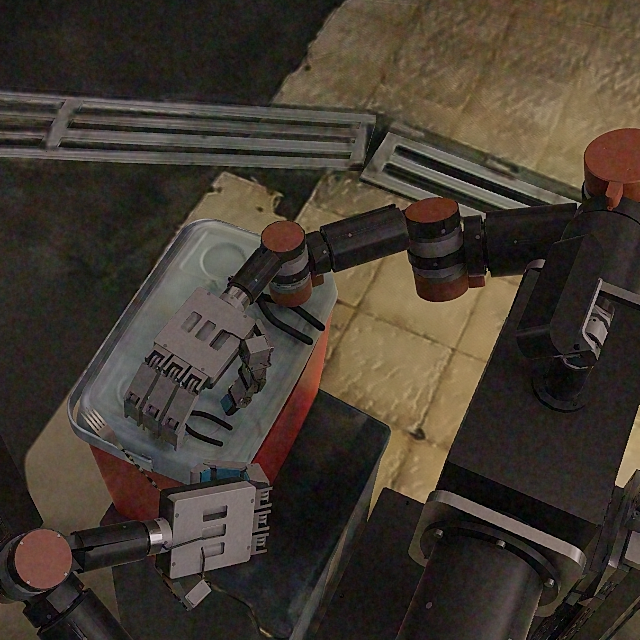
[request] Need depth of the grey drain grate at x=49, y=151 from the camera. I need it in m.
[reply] The depth is 3.13 m.
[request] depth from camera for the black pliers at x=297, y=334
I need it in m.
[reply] I'd estimate 1.63 m.
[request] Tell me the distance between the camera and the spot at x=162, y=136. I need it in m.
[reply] I'd say 3.20 m.
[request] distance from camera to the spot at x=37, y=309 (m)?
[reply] 2.84 m from the camera.
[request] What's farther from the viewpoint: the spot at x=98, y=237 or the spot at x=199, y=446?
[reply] The spot at x=98, y=237 lies farther out.
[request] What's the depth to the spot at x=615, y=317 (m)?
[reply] It's about 1.28 m away.
